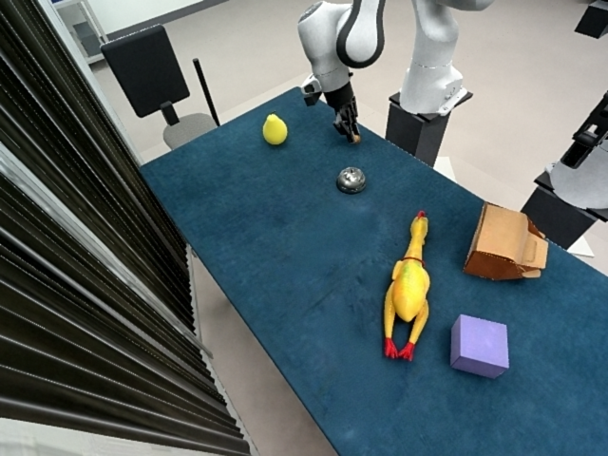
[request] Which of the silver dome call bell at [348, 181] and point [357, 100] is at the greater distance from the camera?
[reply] point [357, 100]
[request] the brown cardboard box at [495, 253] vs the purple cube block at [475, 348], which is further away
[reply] the brown cardboard box
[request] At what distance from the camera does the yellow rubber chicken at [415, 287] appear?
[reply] 24.1 inches
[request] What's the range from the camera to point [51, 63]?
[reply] 29.8 inches
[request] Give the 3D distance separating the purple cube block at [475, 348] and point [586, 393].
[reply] 8.0 inches
